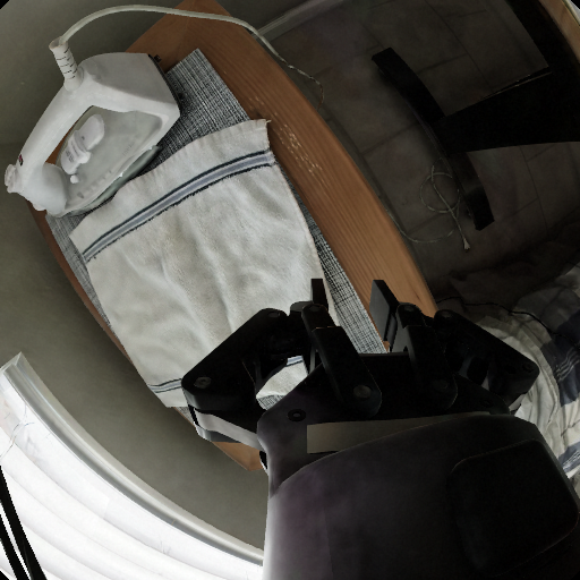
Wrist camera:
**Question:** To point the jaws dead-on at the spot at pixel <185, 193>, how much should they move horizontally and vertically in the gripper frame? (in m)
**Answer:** 0.152 m left, 0.054 m up

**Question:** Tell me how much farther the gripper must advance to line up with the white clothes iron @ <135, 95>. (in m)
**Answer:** About 0.056 m

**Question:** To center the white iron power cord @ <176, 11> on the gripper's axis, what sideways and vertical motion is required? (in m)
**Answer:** 0.117 m left, 0.205 m up

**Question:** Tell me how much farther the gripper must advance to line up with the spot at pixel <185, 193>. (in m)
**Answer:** About 0.132 m

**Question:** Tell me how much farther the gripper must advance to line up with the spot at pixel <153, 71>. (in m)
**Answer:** About 0.096 m

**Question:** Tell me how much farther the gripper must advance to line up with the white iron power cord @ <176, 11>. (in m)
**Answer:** About 0.027 m

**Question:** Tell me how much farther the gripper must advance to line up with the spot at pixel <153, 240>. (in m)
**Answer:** About 0.123 m

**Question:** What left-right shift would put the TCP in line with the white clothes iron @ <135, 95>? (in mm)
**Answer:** 164 mm left

